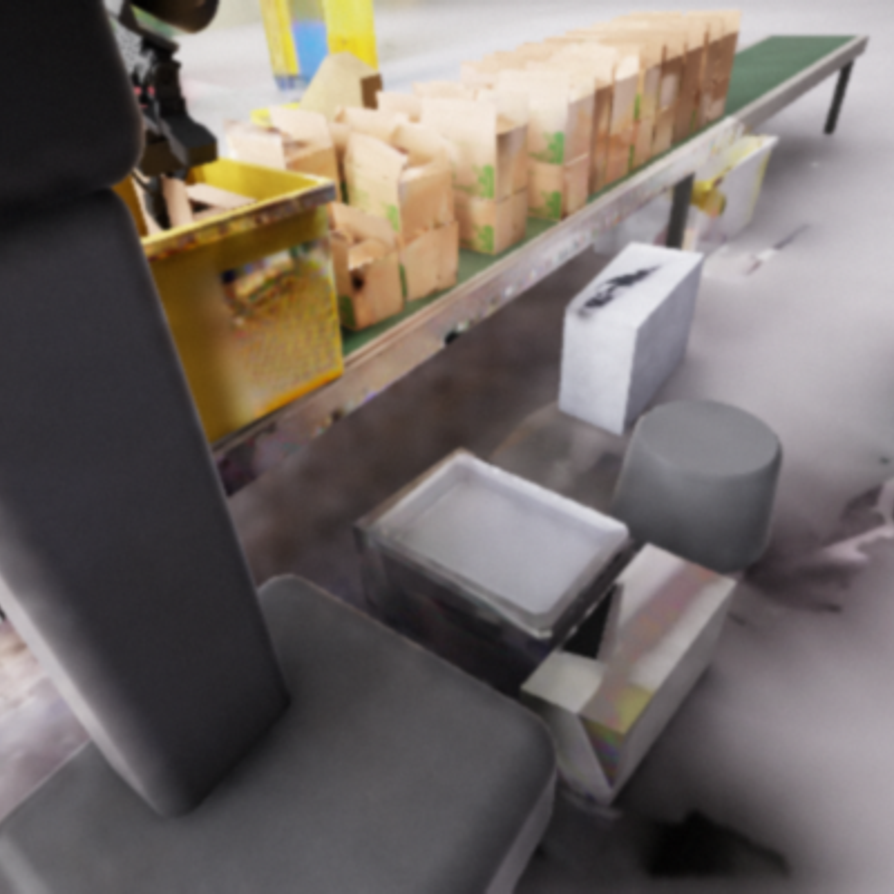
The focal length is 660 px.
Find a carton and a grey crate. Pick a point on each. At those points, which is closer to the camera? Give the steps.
Carton: pixel (398, 186), depth ~ 113.4 cm
Grey crate: pixel (548, 557), depth ~ 97.9 cm
Compare the depths: 97.9 < 113.4
Answer: grey crate
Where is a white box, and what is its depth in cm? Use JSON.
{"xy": [617, 327], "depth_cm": 138.5}
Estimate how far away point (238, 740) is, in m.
0.694
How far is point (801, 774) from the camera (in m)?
0.899
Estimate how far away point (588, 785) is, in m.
0.877
